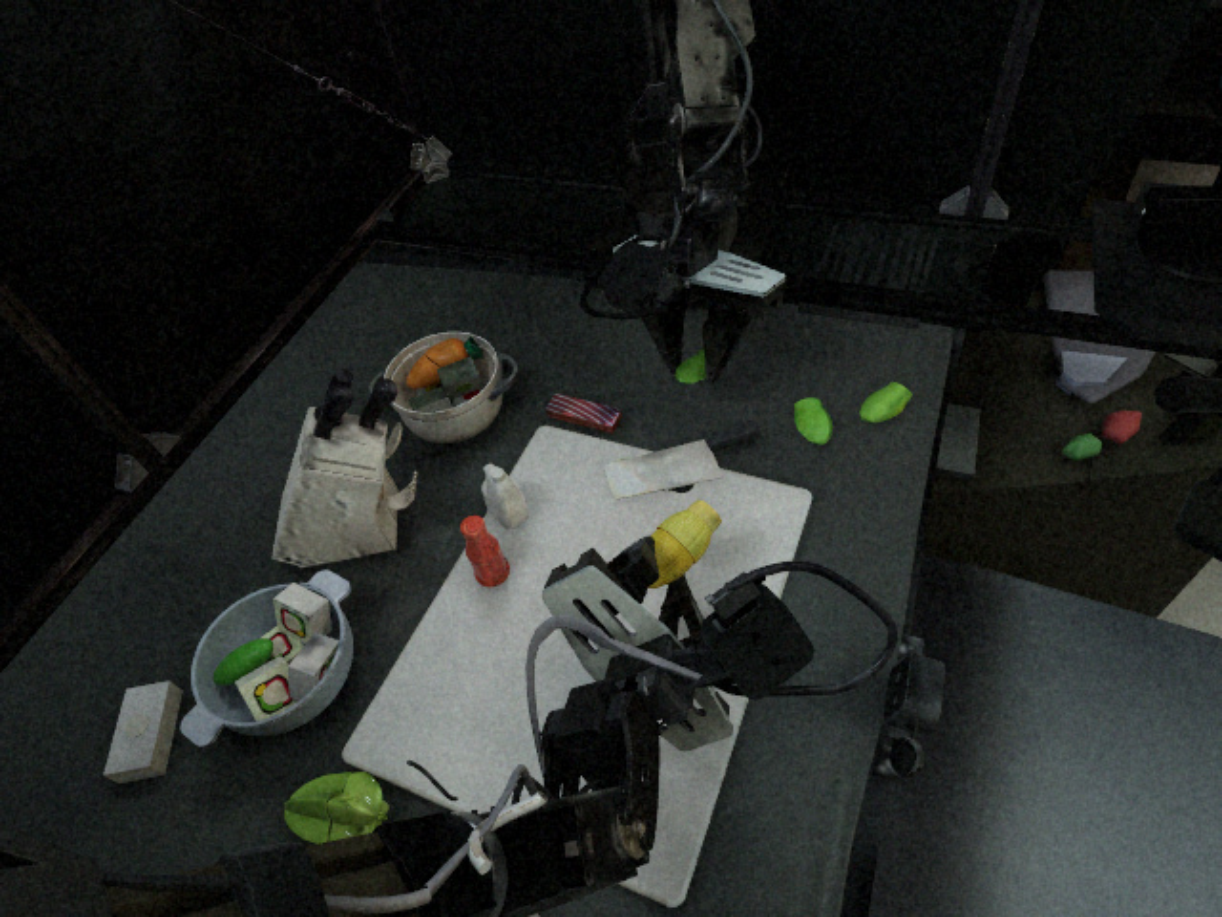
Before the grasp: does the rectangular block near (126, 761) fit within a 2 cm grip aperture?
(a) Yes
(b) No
b
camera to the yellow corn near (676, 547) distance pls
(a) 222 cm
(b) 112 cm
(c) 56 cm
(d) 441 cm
c
